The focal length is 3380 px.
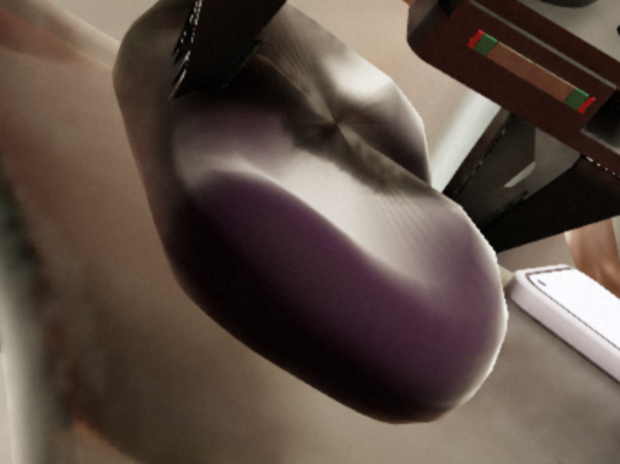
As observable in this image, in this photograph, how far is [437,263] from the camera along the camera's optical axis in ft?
2.577

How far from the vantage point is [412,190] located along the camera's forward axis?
81.5 centimetres

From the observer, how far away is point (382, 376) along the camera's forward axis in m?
0.759

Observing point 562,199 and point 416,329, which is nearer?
point 416,329

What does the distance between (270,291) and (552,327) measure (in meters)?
0.404

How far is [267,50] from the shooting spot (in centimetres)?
87.6

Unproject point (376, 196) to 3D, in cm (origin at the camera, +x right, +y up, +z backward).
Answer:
(1.6, 0.9, -80.8)

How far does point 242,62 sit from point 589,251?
25.77 inches

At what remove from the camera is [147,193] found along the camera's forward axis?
0.803 metres

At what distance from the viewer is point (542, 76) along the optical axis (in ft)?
2.582

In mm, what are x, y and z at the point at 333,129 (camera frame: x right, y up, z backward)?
(6, 25, -835)

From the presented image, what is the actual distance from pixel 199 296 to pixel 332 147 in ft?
0.232

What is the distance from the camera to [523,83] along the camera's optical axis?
789mm

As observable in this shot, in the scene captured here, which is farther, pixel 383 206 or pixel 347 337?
pixel 383 206

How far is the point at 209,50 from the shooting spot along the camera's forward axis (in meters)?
0.801

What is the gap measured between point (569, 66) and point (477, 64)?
0.021 m

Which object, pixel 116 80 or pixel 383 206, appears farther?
pixel 116 80
